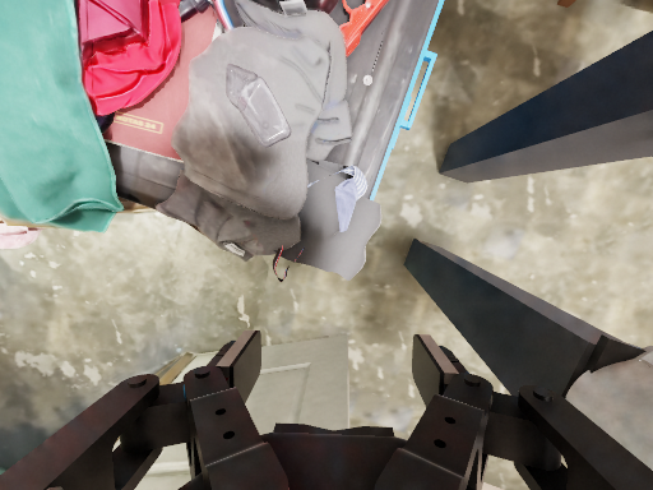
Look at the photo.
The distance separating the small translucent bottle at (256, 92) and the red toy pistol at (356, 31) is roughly 5.9 in.
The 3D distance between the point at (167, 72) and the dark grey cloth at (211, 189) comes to 5.7 in.
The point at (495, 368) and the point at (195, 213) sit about 22.5 in from each other.
